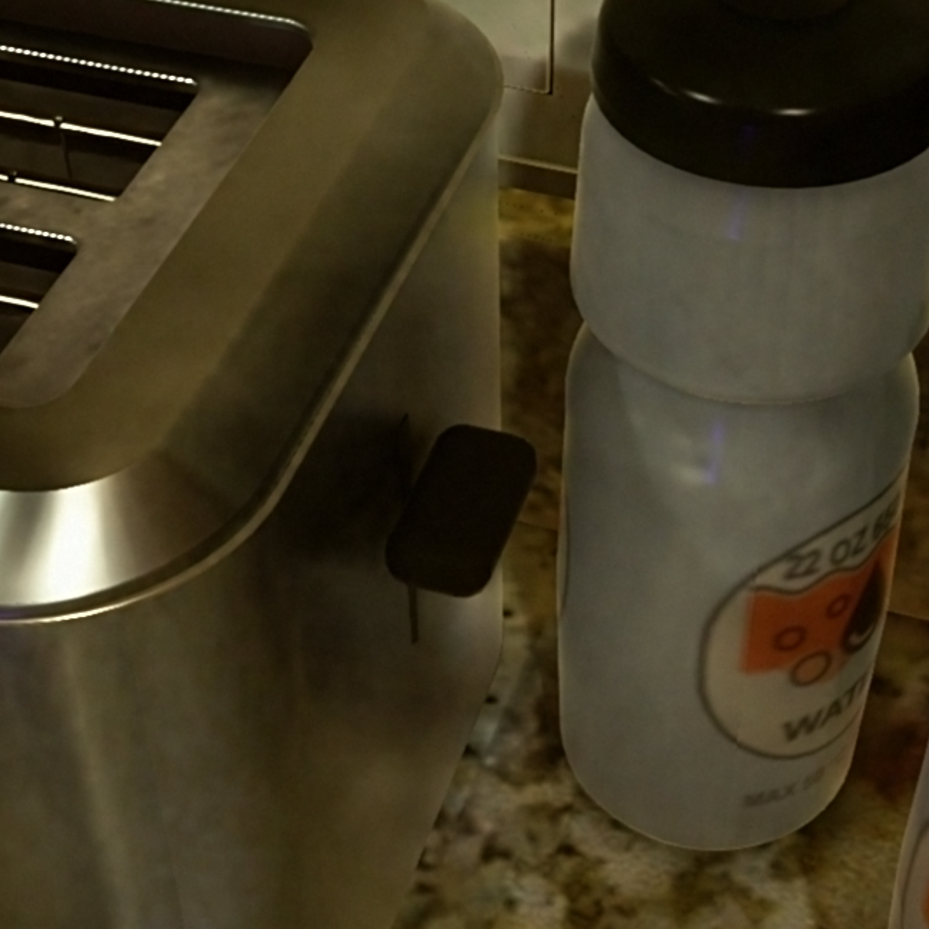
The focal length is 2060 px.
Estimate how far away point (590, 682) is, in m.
0.467
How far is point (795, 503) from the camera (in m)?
0.407
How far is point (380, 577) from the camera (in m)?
0.394
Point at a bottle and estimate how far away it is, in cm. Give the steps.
Position in the image: (690, 657)
Opposite edges: (562, 463), (904, 491)
Apparent size = sqrt((904 - 562)^2 + (491 - 463)^2) = 343 px
Actual size: about 7.1 cm
Depth = focal length * actual size / apparent size = 2060 * 7.1 / 343 = 42.6 cm
